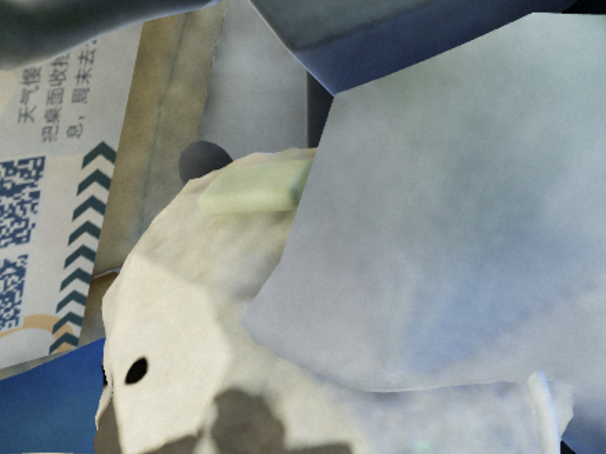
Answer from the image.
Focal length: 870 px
<question>depth of the point at (x=376, y=323)
A) 8.1 cm
B) 11.4 cm
C) 5.8 cm
D) 16.0 cm</question>
<answer>A)</answer>
<question>Could you tell me how far apart the point at (x=290, y=450) and the point at (x=227, y=65) really are?
A) 16.7 cm
B) 10.0 cm</question>
<answer>B)</answer>
<question>Am I right that the point at (x=227, y=65) is closer to the camera than the point at (x=330, y=320), or not?
A) Yes
B) No</question>
<answer>B)</answer>
<question>Tell me the distance from the viewpoint to the point at (x=376, y=115).
A) 8.7 cm
B) 12.4 cm</question>
<answer>A)</answer>
<question>whats closer to the camera the point at (x=479, y=253) or the point at (x=17, y=403)
A) the point at (x=17, y=403)
B) the point at (x=479, y=253)</question>
<answer>B)</answer>
